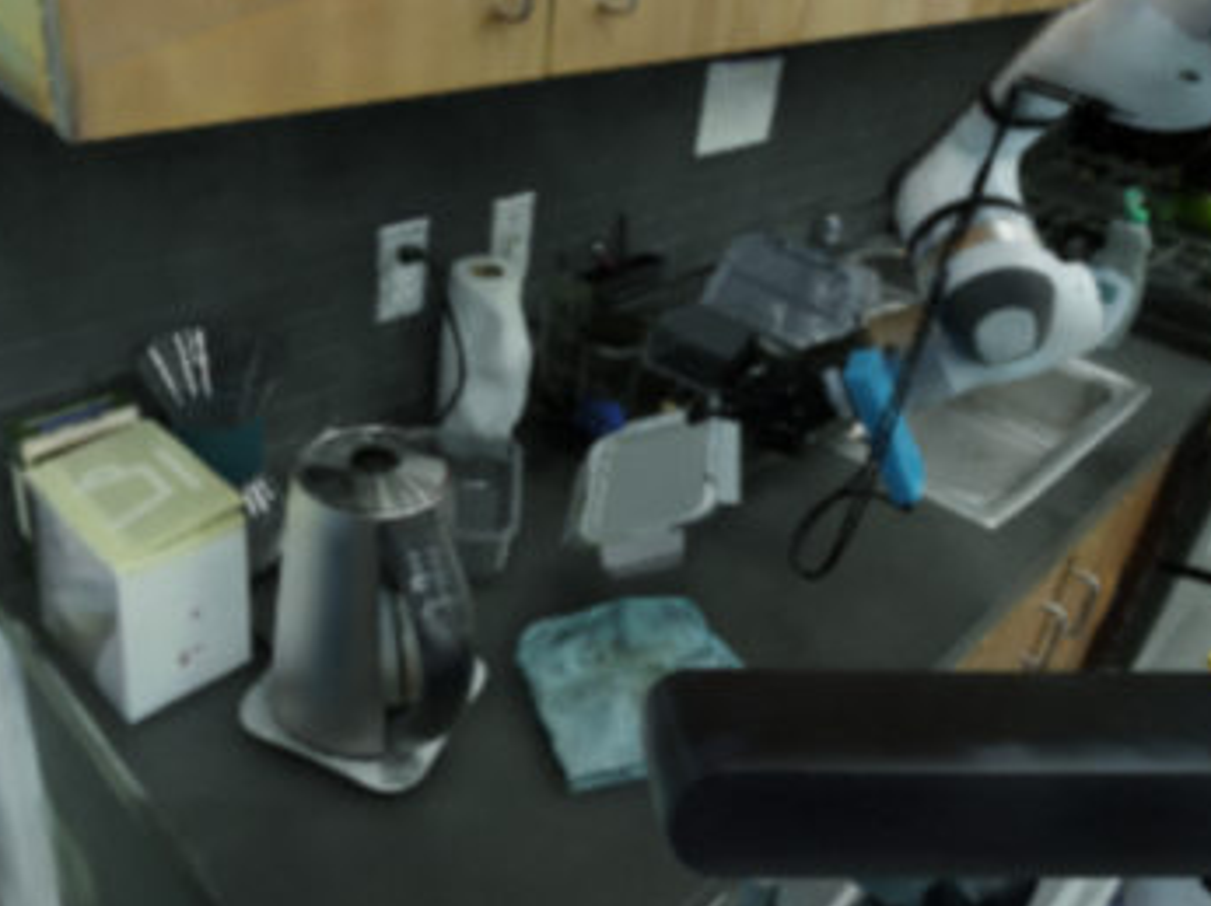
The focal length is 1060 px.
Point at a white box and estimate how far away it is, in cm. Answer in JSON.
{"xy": [145, 610], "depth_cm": 80.6}
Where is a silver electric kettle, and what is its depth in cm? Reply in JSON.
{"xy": [379, 540], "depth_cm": 73.4}
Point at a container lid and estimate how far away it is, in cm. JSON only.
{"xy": [652, 508], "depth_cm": 89.9}
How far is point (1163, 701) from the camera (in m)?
0.256
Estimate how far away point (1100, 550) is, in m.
1.578
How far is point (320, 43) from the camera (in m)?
0.627
